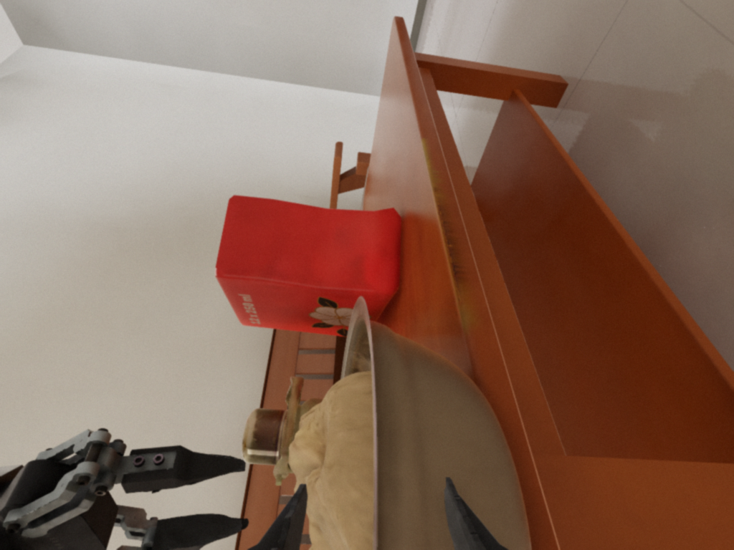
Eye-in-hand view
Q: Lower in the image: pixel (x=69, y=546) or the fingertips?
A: pixel (x=69, y=546)
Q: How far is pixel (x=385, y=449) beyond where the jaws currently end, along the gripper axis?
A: 1.3 inches
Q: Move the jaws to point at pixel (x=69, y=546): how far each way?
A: 7.2 inches to the left, 4.6 inches down
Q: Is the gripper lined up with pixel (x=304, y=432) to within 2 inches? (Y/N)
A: N
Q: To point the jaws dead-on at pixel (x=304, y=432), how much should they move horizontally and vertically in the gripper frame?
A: 1.9 inches to the left, 2.9 inches down
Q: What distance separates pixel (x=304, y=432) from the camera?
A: 10.9 inches
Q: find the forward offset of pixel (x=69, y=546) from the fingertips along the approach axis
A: 4.2 inches
